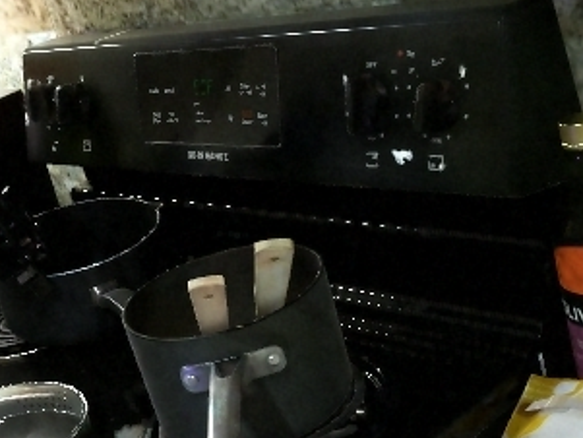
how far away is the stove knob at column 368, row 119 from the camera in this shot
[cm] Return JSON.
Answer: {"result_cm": 96.9}
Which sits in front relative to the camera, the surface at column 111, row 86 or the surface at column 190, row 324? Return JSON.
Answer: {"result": "surface at column 190, row 324"}
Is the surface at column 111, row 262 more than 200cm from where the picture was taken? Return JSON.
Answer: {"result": false}
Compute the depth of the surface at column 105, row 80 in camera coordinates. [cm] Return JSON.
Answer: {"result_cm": 127.9}
